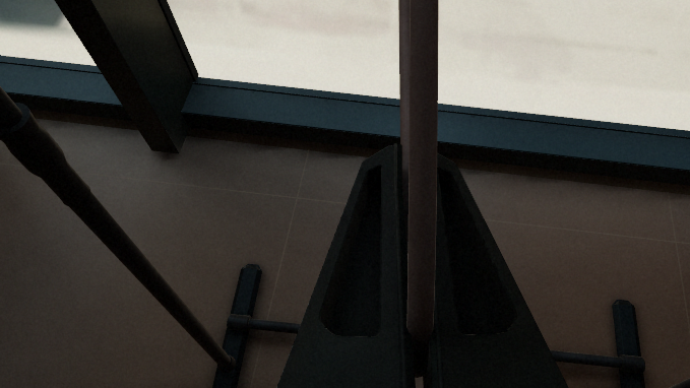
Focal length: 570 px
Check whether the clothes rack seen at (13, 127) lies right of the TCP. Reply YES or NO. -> NO
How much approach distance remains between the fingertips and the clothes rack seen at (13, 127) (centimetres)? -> 22.9 centimetres in the pointing direction.
